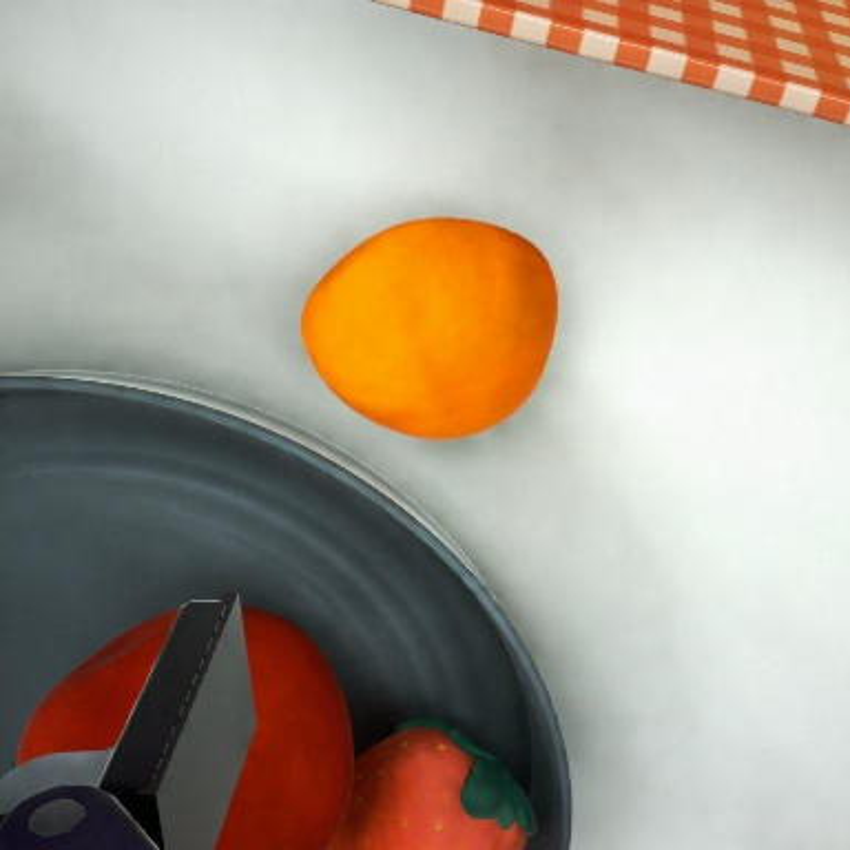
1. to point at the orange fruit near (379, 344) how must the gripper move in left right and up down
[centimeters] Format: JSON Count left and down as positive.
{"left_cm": 4.0, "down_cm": -0.1}
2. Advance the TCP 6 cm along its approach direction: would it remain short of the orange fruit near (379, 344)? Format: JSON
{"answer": true}
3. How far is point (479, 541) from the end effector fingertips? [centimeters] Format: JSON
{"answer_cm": 16.6}
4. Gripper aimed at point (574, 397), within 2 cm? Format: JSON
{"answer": false}
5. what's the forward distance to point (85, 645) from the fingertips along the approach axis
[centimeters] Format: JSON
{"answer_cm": 14.0}
